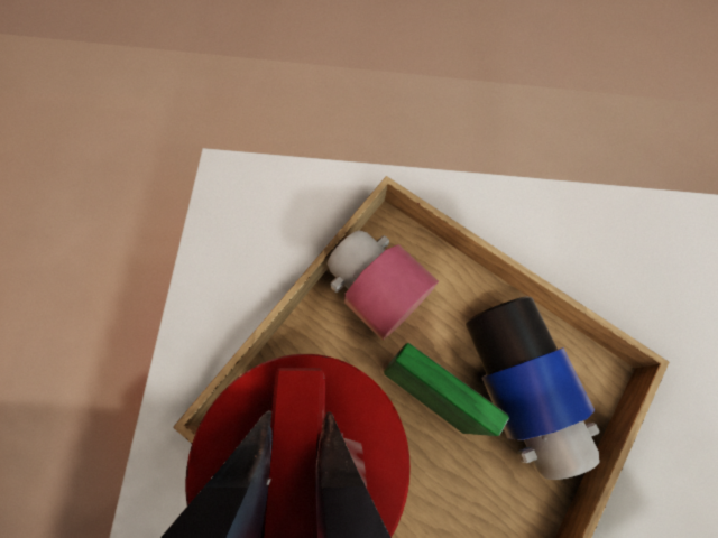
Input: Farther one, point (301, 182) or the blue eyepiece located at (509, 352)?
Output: Point (301, 182), I'd say.
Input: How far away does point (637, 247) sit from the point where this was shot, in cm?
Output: Around 20.1 centimetres.
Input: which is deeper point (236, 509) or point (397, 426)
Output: Point (397, 426) is the more distant one.
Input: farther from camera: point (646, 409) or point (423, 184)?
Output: Point (423, 184) is further away.
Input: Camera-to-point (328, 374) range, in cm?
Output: Close to 12.1 centimetres.
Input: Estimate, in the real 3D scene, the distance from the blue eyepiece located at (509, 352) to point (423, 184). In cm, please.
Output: About 9.5 centimetres apart.
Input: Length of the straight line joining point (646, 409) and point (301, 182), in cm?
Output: Roughly 17.3 centimetres.
